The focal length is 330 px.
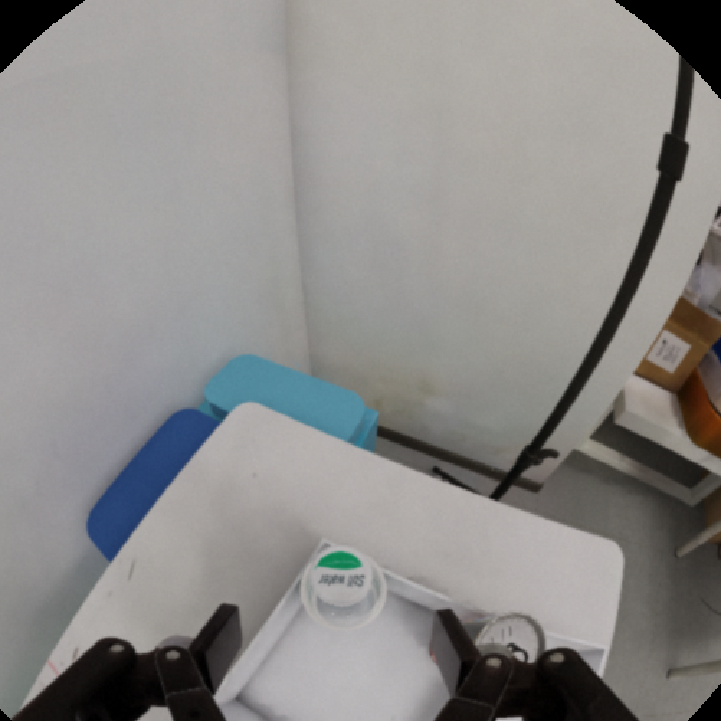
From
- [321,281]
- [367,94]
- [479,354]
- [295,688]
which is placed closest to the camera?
[295,688]

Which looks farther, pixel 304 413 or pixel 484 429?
pixel 484 429

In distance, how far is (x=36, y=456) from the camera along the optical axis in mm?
257

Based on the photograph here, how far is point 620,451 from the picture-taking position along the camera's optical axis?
3.230 ft

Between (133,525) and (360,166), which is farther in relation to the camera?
(360,166)

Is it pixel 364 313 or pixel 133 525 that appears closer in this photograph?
pixel 133 525

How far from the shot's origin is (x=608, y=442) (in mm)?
1018

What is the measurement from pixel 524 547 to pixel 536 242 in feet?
1.57

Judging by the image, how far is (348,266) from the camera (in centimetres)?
69.7

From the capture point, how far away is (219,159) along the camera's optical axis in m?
0.42

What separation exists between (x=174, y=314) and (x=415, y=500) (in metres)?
0.44

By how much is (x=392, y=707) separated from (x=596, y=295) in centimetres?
67.9

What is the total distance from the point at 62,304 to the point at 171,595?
36.2 cm

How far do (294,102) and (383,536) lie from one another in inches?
28.72

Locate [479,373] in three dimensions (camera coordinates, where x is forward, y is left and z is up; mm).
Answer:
(724, -278, -27)

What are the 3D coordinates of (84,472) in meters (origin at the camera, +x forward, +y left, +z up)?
(0.336, 0.409, -0.155)

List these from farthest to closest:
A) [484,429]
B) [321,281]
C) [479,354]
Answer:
[484,429] → [321,281] → [479,354]

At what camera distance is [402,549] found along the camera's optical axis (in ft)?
1.01

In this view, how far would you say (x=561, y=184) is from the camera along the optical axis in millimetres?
407

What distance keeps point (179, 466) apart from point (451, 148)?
26.15 inches

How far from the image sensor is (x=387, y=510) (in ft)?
1.13

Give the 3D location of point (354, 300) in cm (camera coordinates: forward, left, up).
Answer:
(74.9, 1.3, 14.1)

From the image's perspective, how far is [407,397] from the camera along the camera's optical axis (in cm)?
88.2
